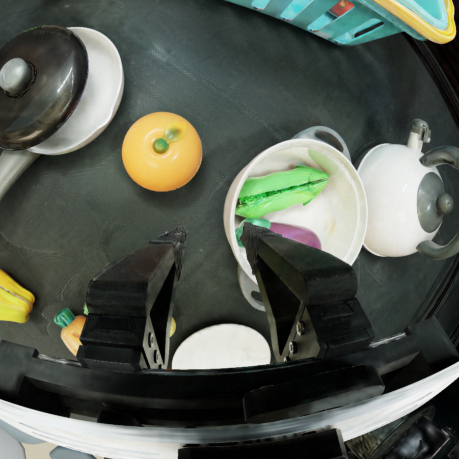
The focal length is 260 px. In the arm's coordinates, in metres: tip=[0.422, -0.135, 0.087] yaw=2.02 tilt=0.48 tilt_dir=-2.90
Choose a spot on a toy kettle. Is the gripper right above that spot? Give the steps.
Toy kettle: pixel (396, 164)
Where the gripper would land: (200, 217)
Gap right in the picture ≈ 0.173 m
Gap up in the picture ≈ 0.046 m
Picture right, in the arm's axes = (cos(yaw), sin(yaw)) = (cos(2.02), sin(2.02)) = (-0.434, 0.901)
Picture up, in the arm's axes = (-sin(yaw), cos(yaw)) = (-0.901, -0.434)
Move = gap right * picture right + gap up * picture up = 0.173 * (-0.434, 0.901) + 0.046 * (-0.901, -0.434) = (-0.117, 0.136) m
Target = tip + move = (0.422, -0.135) + (-0.117, 0.136) = (0.305, 0.001) m
Length of the move = sqrt((-0.117)^2 + 0.136^2) = 0.179 m
Lined up (within 0.02 m)? 0.179 >= 0.02, so no
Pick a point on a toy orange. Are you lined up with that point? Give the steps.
Toy orange: pixel (172, 161)
Where the gripper would land: (200, 217)
Gap right in the picture ≈ -0.023 m
Gap up in the picture ≈ 0.042 m
Picture right, in the arm's axes = (cos(yaw), sin(yaw)) = (cos(2.02), sin(2.02)) = (-0.434, 0.901)
Picture up, in the arm's axes = (-sin(yaw), cos(yaw)) = (-0.901, -0.434)
Move = gap right * picture right + gap up * picture up = -0.023 * (-0.434, 0.901) + 0.042 * (-0.901, -0.434) = (-0.028, -0.039) m
Target = tip + move = (0.422, -0.135) + (-0.028, -0.039) = (0.394, -0.174) m
Length of the move = sqrt((-0.028)^2 + (-0.039)^2) = 0.048 m
Lined up (within 0.02 m)? 0.048 >= 0.02, so no
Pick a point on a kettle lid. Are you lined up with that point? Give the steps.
Kettle lid: pixel (430, 209)
Where the gripper would land: (200, 217)
Gap right in the picture ≈ 0.194 m
Gap up in the picture ≈ 0.007 m
Picture right, in the arm's axes = (cos(yaw), sin(yaw)) = (cos(2.02), sin(2.02)) = (-0.434, 0.901)
Picture up, in the arm's axes = (-sin(yaw), cos(yaw)) = (-0.901, -0.434)
Move = gap right * picture right + gap up * picture up = 0.194 * (-0.434, 0.901) + 0.007 * (-0.901, -0.434) = (-0.091, 0.172) m
Target = tip + move = (0.422, -0.135) + (-0.091, 0.172) = (0.331, 0.037) m
Length of the move = sqrt((-0.091)^2 + 0.172^2) = 0.195 m
Lined up (within 0.02 m)? 0.195 >= 0.02, so no
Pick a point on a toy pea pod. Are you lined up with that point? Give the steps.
Toy pea pod: pixel (266, 181)
Where the gripper would land: (200, 217)
Gap right in the picture ≈ 0.051 m
Gap up in the picture ≈ 0.030 m
Picture right, in the arm's axes = (cos(yaw), sin(yaw)) = (cos(2.02), sin(2.02)) = (-0.434, 0.901)
Picture up, in the arm's axes = (-sin(yaw), cos(yaw)) = (-0.901, -0.434)
Move = gap right * picture right + gap up * picture up = 0.051 * (-0.434, 0.901) + 0.030 * (-0.901, -0.434) = (-0.049, 0.033) m
Target = tip + move = (0.422, -0.135) + (-0.049, 0.033) = (0.373, -0.102) m
Length of the move = sqrt((-0.049)^2 + 0.033^2) = 0.059 m
Lined up (within 0.02 m)? 0.059 >= 0.02, so no
